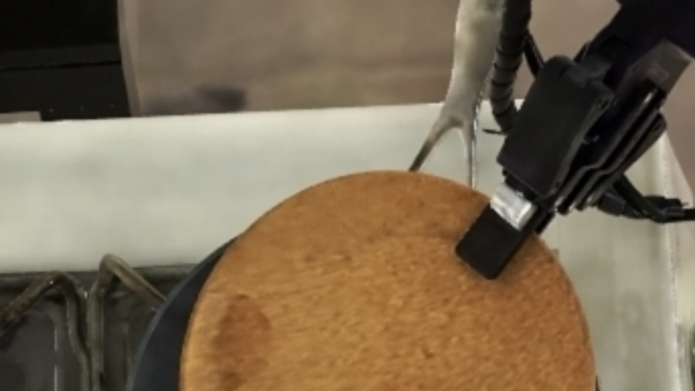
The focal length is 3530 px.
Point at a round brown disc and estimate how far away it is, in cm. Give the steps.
Position in the image: (359, 383)
Endpoints: (180, 383), (595, 383)
Apparent span = 595 - 180 = 415 px
Real span: about 18.2 cm
Depth = focal length * real span / apparent span = 3530 * 18.2 / 415 = 154.8 cm
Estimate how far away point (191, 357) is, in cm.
152.0
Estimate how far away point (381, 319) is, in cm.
149.9
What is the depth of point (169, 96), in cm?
266.7
